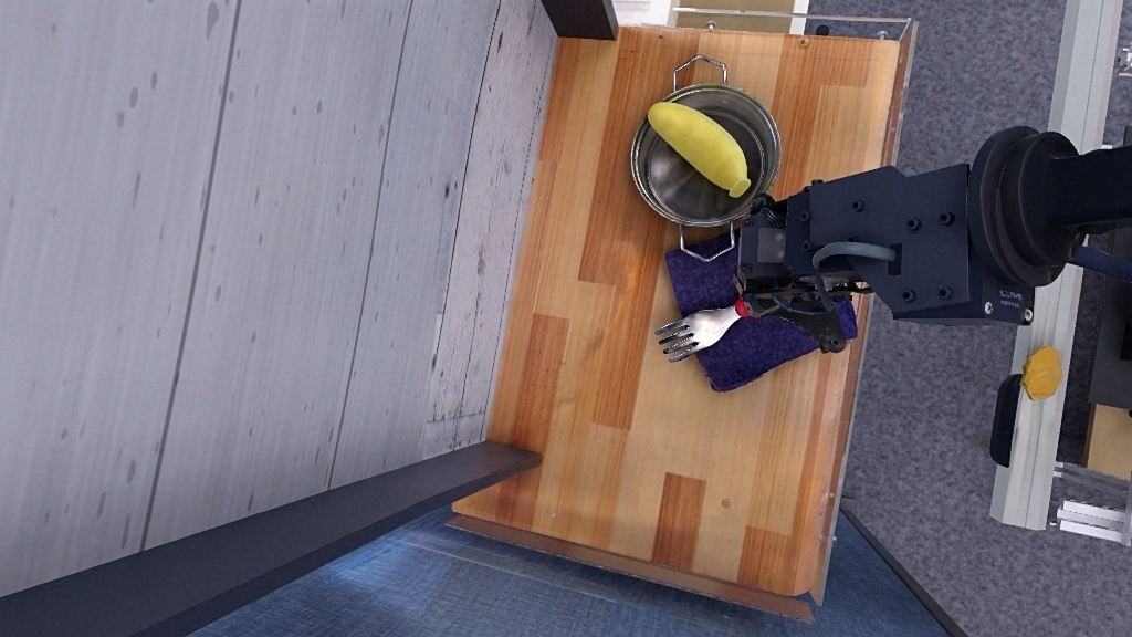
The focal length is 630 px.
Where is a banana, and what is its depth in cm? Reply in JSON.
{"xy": [688, 141], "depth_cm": 43.6}
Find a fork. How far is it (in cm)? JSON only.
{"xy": [716, 319], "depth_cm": 43.1}
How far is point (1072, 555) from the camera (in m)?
0.905
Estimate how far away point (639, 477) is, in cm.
46.0
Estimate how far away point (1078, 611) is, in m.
0.898
